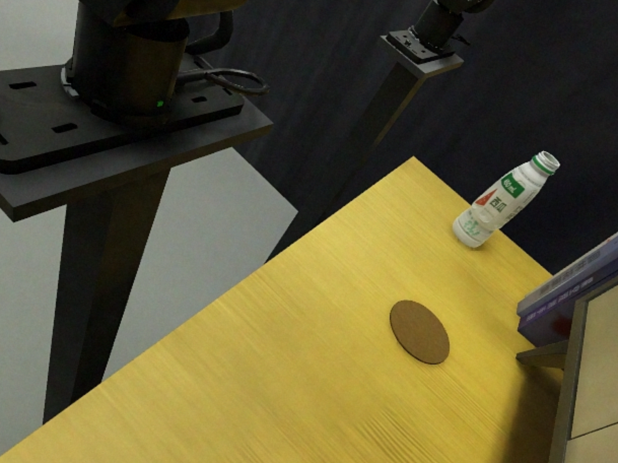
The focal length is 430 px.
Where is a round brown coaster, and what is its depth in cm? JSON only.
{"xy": [434, 349], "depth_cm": 58.2}
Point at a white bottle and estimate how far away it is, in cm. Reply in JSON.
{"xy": [494, 209], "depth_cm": 73.8}
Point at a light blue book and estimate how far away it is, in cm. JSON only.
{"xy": [577, 272], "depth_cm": 65.4}
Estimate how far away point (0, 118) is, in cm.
23.5
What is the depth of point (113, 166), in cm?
26.4
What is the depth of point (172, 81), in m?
0.28
